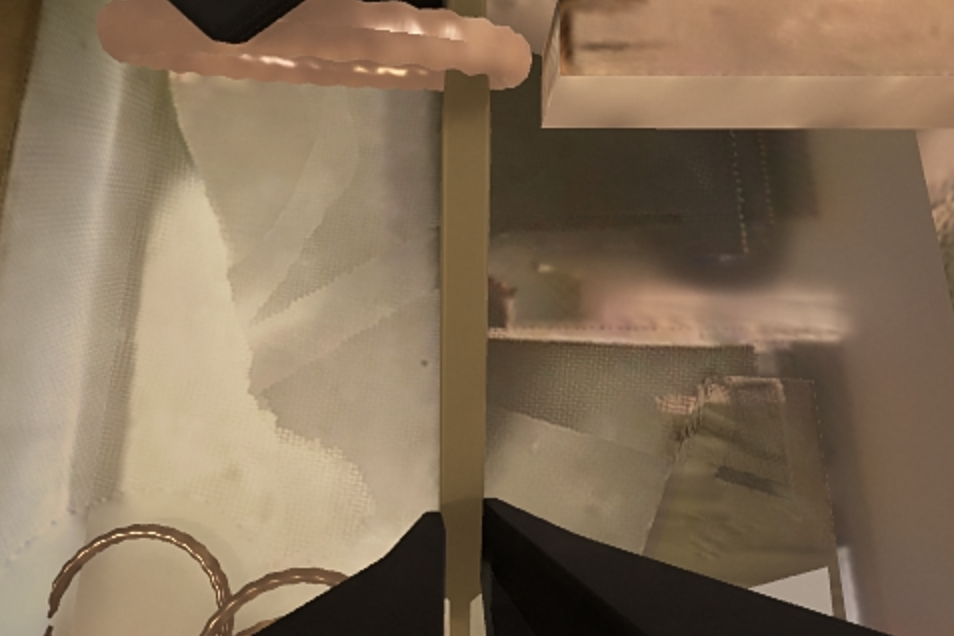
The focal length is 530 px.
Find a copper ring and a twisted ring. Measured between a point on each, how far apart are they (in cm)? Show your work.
Copper ring: at (363, 51), depth ≈ 5.1 cm
Twisted ring: at (267, 583), depth ≈ 14.5 cm
Difference in the image plane ≈ 9.8 cm
Depth difference = 14.5 − 5.1 = 9.4 cm
Total distance = √(difference in the image plane² + depth difference²) = √(9.8² + 9.4²) = 13.6 cm
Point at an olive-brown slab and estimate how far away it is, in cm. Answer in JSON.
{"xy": [765, 463], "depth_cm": 15.6}
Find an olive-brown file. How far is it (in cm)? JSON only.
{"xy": [459, 185], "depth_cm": 8.0}
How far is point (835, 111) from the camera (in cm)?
8.1
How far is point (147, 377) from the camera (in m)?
0.174
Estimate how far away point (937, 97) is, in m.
0.078
